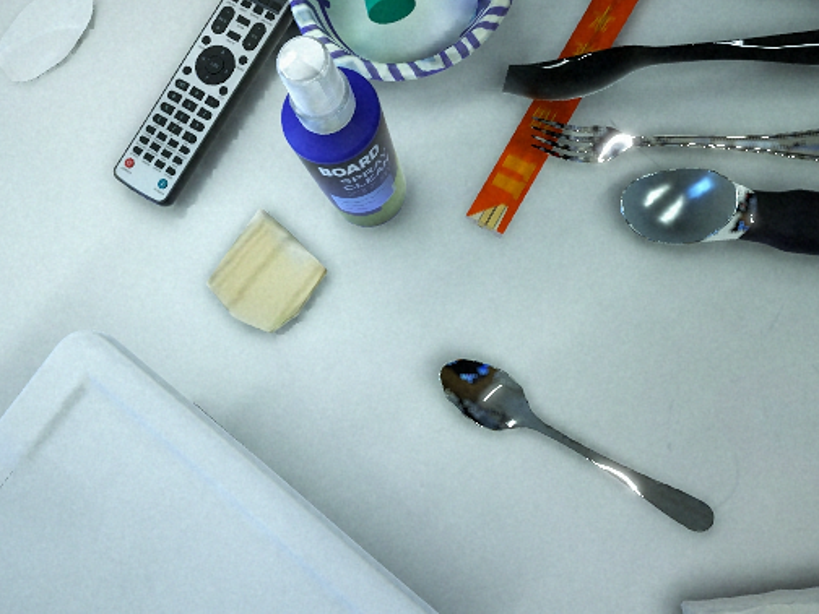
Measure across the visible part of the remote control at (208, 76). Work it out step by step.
True span ≈ 5.0 cm
Opposite edges: (183, 60), (241, 97)
Span in pixels = √((241 - 183)² + (97 - 60)²) = 69 px
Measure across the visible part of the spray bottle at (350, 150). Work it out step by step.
True span ≈ 4.7 cm
Opposite edges: (308, 172), (388, 131)
Span in pixels = √((388 - 308)² + (172 - 131)²) = 90 px
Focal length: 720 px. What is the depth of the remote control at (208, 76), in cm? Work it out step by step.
Depth = focal length × true span / span in pixels = 720 × 5.0 / 69 = 52.2 cm
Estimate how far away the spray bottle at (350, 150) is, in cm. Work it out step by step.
Depth = focal length × true span / span in pixels = 720 × 4.7 / 90 = 37.6 cm
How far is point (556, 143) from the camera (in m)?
0.455
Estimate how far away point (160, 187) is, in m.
0.495
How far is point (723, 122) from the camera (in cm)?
44.8
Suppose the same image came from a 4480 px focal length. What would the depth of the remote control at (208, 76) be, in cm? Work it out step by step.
Depth = focal length × true span / span in pixels = 4480 × 5.0 / 69 = 324.6 cm
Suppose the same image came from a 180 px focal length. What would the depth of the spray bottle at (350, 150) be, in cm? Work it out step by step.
Depth = focal length × true span / span in pixels = 180 × 4.7 / 90 = 9.4 cm
